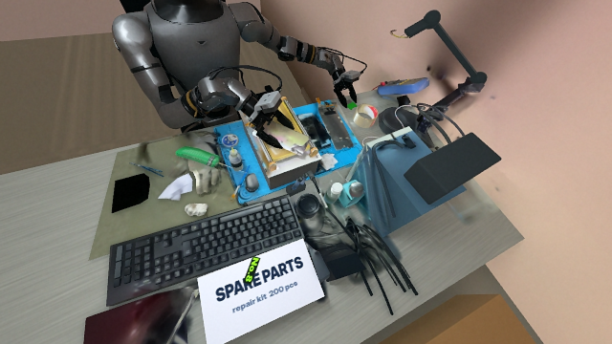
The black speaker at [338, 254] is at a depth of twenty inches.
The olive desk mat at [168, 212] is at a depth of twenty-three inches.
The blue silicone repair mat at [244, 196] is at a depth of twenty-five inches.
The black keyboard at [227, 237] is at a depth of twenty-two inches.
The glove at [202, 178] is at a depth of twenty-five inches.
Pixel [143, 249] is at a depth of twenty-one inches.
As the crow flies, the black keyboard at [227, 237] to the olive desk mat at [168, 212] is seven inches.
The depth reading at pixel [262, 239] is twenty-two inches.
